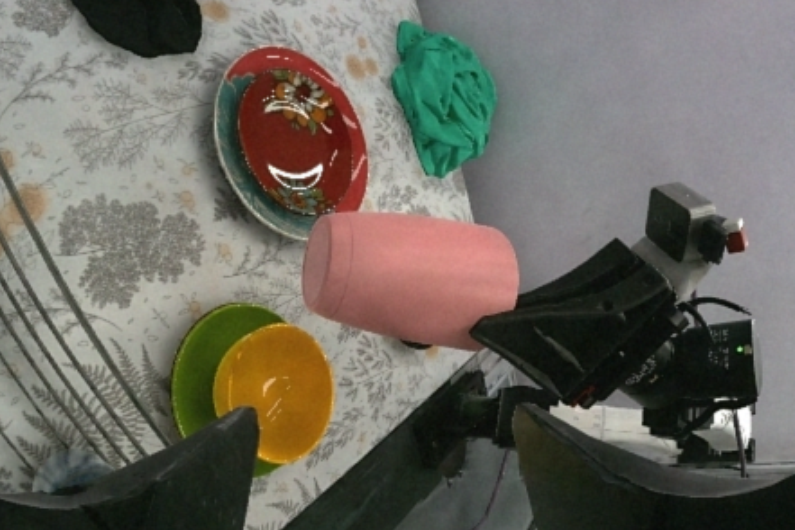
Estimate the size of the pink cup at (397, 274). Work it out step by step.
Actual size ≈ 12.0 cm
Opposite edges: (303, 259), (517, 294)
Size in pixels = sqrt((517 - 303)^2 + (294 - 259)^2) = 217 px
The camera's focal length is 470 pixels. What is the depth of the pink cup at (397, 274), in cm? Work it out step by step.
Distance from the camera = focal length * actual size / size in pixels = 470 * 12.0 / 217 = 26.0 cm
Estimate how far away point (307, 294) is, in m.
0.250
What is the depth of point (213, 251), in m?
0.388
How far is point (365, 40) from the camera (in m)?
0.578
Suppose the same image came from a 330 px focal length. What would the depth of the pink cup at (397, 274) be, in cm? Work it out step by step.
Distance from the camera = focal length * actual size / size in pixels = 330 * 12.0 / 217 = 18.2 cm
